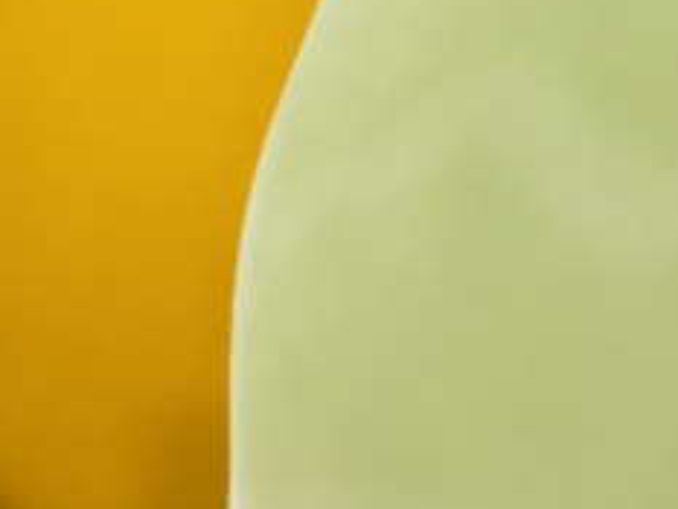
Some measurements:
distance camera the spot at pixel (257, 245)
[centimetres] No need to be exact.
13 centimeters
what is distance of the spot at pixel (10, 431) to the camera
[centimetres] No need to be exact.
20 centimeters
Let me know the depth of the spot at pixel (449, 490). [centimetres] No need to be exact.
10 centimeters
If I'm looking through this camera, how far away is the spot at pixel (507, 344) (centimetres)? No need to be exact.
10 centimeters
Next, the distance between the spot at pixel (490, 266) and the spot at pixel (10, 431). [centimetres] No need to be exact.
11 centimeters
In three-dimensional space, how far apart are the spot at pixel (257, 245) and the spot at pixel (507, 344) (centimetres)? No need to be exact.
4 centimeters
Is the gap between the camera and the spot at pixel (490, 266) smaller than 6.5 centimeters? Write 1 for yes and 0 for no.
0
